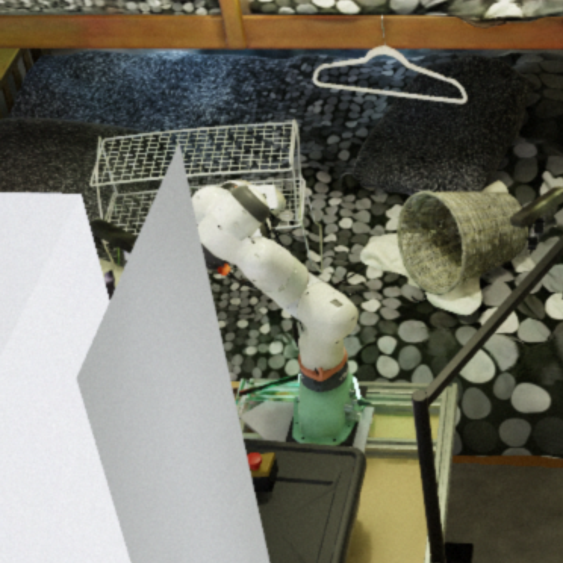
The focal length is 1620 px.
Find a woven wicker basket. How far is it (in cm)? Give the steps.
Location: (497, 247)
Opposite edges: (398, 242), (526, 242)
Apparent size = 526 - 398 = 128 px
True size: about 35.5 cm
Depth = focal length * true size / apparent size = 1620 * 35.5 / 128 = 449.3 cm
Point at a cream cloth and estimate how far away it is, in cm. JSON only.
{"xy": [376, 251], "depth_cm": 460.1}
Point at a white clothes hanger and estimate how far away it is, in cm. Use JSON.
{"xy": [388, 50], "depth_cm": 427.8}
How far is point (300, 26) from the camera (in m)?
4.287
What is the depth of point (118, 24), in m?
4.372
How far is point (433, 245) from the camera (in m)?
4.557
